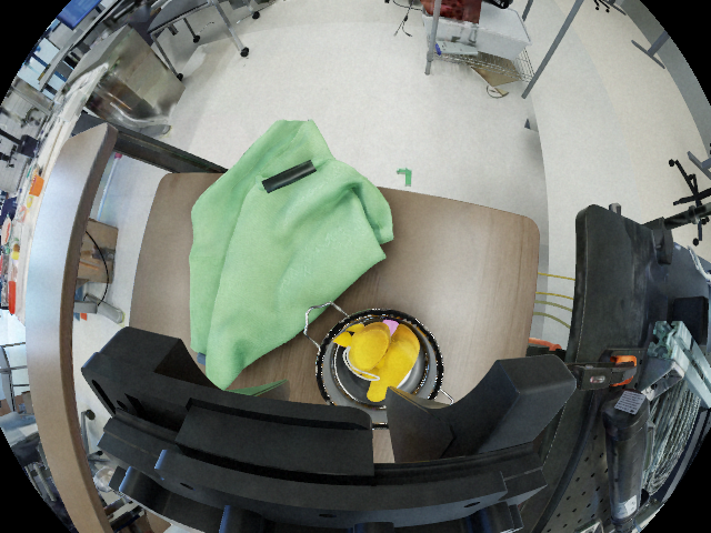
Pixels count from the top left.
The green cloth at <282, 222> appears at a camera distance of 9.0 inches.
The distance between the lens and the surface at <548, 81> is 39.4 inches.
Measured from the camera, the closer of the surface at <397, 254> and the surface at <388, 39> is the surface at <397, 254>.
From the lens, the surface at <450, 271> is about 9.0 inches away.
The surface at <458, 323> appears at a camera distance of 8.7 inches.
Comparing how far the surface at <497, 419> and the surface at <198, 104> are from the camera, the nearer is the surface at <497, 419>.
Going straight from the green cloth at <282, 222> to the surface at <388, 39> covers 60.1 inches.
